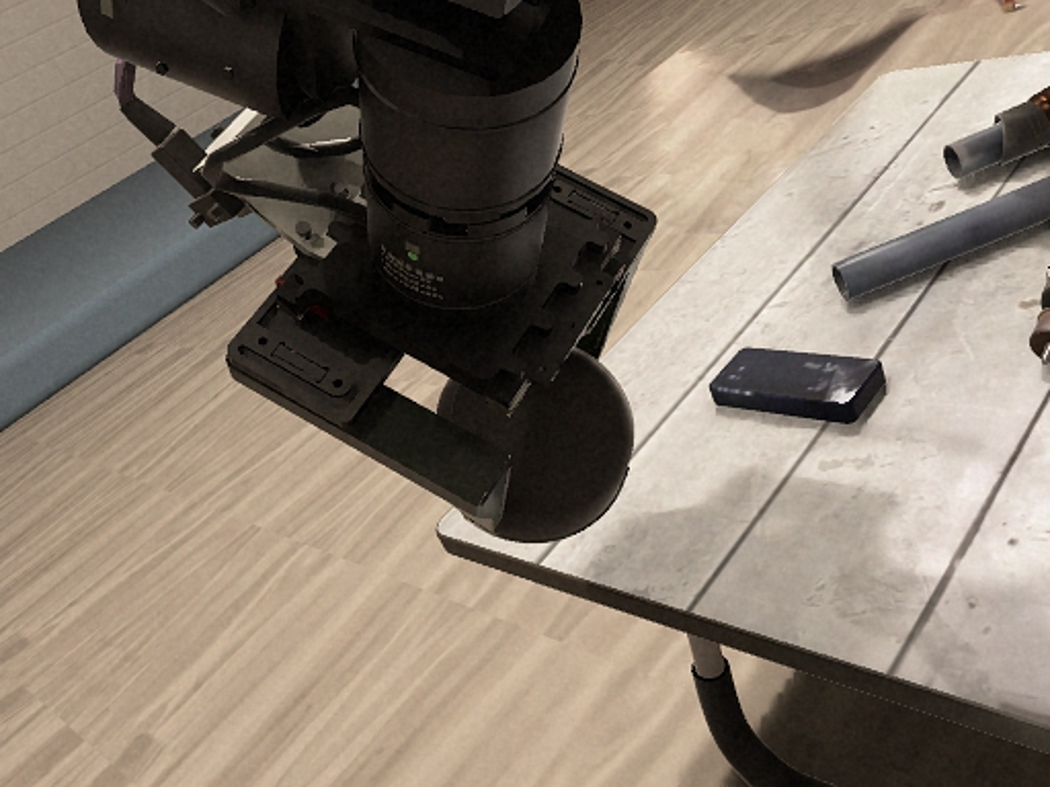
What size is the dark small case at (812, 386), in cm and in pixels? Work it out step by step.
Physical size ≈ 8.9 cm
Edges: (713, 377), (877, 393)
Apparent size = √((877 − 713)² + (393 − 377)²) = 165 px
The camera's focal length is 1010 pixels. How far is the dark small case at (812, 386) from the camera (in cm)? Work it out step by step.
Depth = focal length × physical size ÷ apparent size = 1010 × 8.9 ÷ 165 = 54.5 cm
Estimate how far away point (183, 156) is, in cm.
34.7
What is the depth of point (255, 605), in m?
1.112
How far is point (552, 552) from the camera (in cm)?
51.4
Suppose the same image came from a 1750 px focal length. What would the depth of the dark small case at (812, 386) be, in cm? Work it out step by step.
Depth = focal length × physical size ÷ apparent size = 1750 × 8.9 ÷ 165 = 94.4 cm
